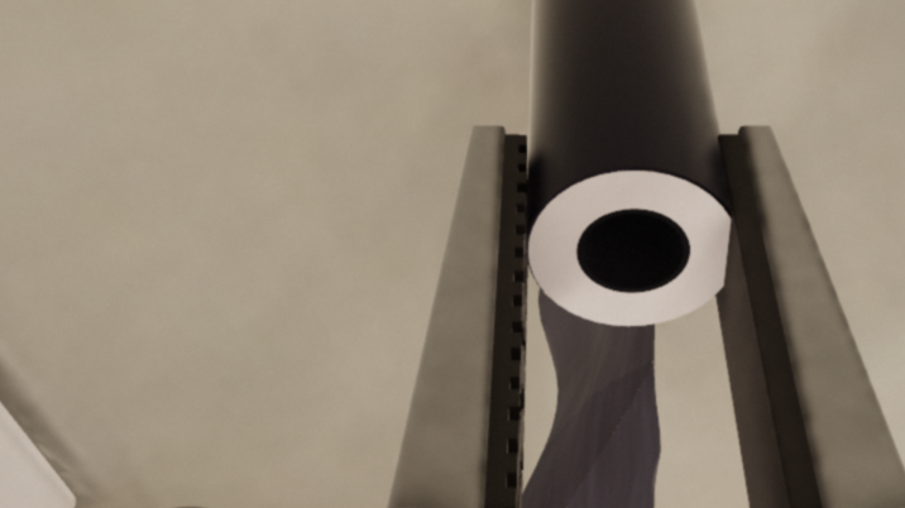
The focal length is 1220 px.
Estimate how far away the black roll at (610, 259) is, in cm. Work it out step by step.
Actual span ≈ 2.6 cm
Edges: (527, 258), (726, 261)
Span in the image = √((726 − 527)² + (261 − 258)²) = 199 px
Depth = focal length × actual span / span in the image = 1220 × 2.6 / 199 = 15.9 cm
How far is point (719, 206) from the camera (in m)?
0.15
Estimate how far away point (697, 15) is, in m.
0.19
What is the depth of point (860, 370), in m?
0.13
